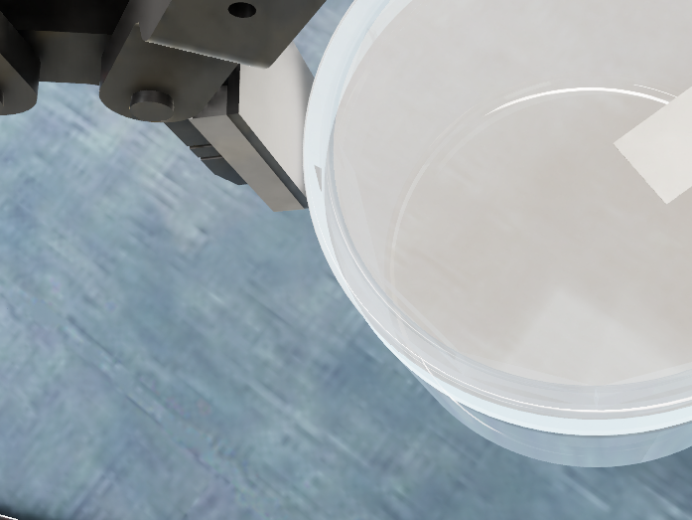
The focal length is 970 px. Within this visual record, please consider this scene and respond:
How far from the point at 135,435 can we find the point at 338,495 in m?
0.048

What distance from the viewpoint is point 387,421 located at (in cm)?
20.1

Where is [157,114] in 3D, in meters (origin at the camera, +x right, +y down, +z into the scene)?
(-0.022, -0.017, 0.114)

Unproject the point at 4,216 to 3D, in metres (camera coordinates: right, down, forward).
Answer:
(-0.083, -0.011, 0.240)

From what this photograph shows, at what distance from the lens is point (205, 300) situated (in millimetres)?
220

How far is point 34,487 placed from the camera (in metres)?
0.216

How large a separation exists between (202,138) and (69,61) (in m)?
0.025

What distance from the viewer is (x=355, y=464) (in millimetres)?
200

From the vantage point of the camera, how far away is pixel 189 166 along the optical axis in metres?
0.231

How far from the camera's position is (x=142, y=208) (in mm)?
231

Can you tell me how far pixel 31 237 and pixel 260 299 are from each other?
6.2 cm

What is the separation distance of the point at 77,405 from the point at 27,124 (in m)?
0.074

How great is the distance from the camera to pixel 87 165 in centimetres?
23.8

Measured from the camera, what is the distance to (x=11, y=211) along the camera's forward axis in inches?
9.44

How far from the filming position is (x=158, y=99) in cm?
11.1

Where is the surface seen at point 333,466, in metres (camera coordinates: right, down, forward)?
(-0.003, 0.043, 0.201)
